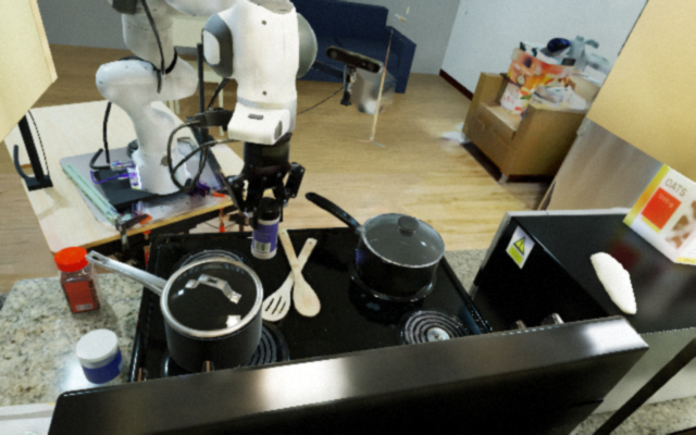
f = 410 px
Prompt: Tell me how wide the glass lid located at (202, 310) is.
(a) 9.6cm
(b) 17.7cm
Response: (b)

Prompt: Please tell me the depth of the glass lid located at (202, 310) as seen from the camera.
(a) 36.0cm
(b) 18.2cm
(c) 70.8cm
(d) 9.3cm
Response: (c)

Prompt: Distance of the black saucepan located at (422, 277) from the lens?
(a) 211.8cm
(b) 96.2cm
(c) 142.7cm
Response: (b)

